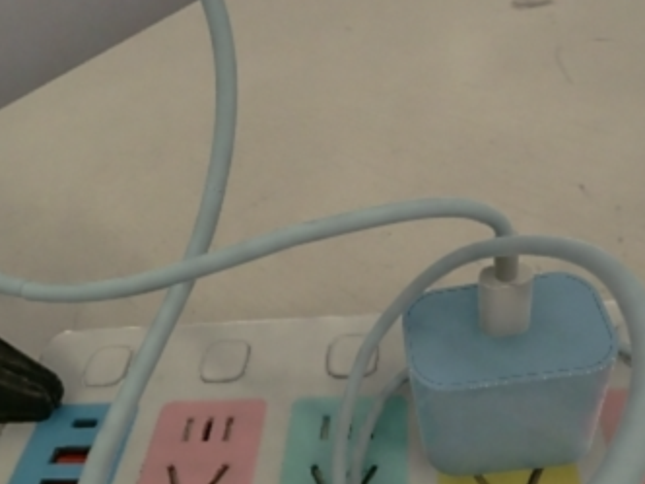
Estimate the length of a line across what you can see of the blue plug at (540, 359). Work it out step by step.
Actual size ≈ 4.1 cm
Endpoints: (410, 376), (617, 350)
Size in the image = √((617 - 410)² + (376 - 350)²) = 209 px
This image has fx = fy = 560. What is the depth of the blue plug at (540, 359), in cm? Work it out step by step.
Depth = focal length × actual size / size in the image = 560 × 4.1 / 209 = 11.0 cm
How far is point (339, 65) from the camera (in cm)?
36.4
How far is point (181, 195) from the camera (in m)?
0.301
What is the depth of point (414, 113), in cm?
31.1
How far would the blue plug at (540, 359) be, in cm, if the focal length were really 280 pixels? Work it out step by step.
Depth = focal length × actual size / size in the image = 280 × 4.1 / 209 = 5.5 cm
